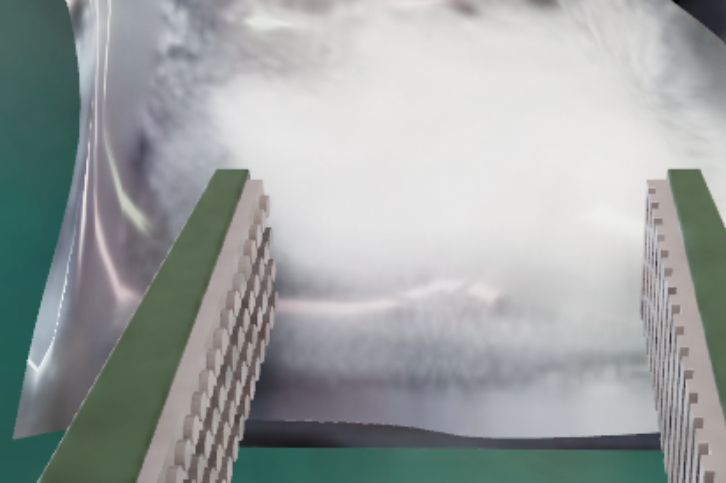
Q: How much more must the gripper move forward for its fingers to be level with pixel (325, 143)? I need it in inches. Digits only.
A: 1.0
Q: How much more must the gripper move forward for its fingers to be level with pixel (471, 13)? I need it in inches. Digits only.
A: 2.0
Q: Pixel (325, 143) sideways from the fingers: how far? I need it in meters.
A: left by 0.022
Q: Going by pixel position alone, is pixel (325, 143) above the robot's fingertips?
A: yes
